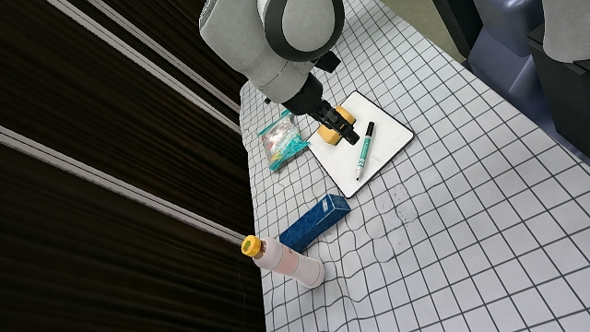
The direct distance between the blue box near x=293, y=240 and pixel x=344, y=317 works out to 22 cm.
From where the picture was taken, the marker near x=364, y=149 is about 82 cm away.
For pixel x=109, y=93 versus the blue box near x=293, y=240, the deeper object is pixel x=109, y=93.
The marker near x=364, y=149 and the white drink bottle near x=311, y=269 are 32 cm apart.
